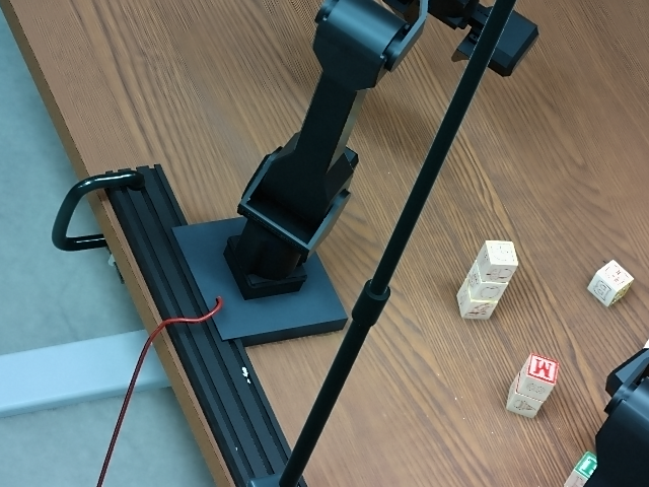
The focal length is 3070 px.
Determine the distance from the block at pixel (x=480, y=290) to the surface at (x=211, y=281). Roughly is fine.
around 28 cm
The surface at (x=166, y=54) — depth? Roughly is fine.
around 323 cm
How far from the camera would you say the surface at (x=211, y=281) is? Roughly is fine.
around 303 cm
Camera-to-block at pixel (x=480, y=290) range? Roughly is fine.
around 309 cm
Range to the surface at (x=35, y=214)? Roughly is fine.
around 401 cm
